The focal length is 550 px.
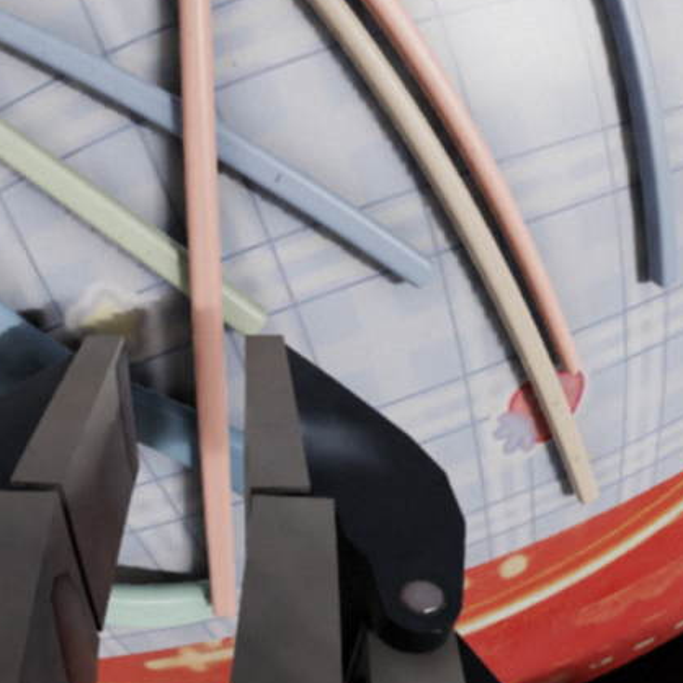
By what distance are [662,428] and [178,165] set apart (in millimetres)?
172

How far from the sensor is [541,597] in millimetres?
200

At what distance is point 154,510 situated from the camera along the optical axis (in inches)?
5.73

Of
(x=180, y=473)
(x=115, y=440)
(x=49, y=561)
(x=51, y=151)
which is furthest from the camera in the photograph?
(x=180, y=473)

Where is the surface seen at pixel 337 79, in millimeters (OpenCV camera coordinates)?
(1, -54, 105)

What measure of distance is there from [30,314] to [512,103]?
123 millimetres

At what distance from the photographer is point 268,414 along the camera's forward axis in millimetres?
65

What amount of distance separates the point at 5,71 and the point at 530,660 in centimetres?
30.0

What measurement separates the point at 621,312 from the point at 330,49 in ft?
0.34

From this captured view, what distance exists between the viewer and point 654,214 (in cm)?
12.5

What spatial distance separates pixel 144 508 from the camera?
5.70 inches

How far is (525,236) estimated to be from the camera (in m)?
0.12

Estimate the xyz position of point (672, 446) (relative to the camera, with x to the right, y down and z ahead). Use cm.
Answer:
(12.2, 3.7, 17.4)

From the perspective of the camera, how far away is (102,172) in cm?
10.4

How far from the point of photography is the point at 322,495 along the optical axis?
0.05m

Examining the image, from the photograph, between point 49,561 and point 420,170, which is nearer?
point 49,561

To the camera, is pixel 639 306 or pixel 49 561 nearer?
pixel 49 561

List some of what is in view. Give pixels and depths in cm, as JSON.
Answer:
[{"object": "beige chopstick", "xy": [402, 105], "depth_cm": 10.4}, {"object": "blue chopstick", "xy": [144, 97], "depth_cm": 9.3}]
